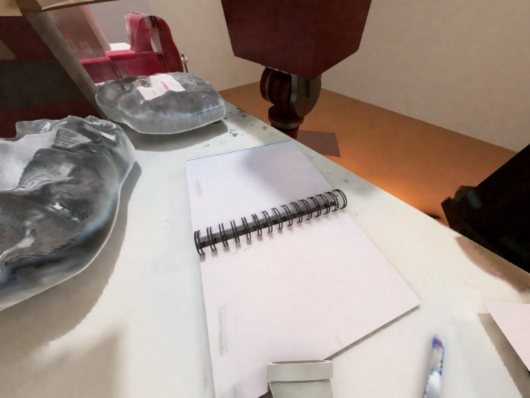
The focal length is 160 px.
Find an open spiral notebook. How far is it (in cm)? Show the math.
Pixel: (317, 266)
Endpoints: (202, 282), (377, 249)
Apparent size = √((377 - 202)² + (282 - 249)²) = 178 px
Actual size ≈ 19.5 cm
Depth = focal length × actual size / apparent size = 160 × 19.5 / 178 = 17.5 cm
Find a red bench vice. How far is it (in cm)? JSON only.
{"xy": [140, 32], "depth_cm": 47.0}
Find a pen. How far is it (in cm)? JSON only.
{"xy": [439, 340], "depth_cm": 13.6}
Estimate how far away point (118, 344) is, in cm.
13.6
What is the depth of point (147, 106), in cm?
27.7
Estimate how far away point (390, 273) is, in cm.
16.9
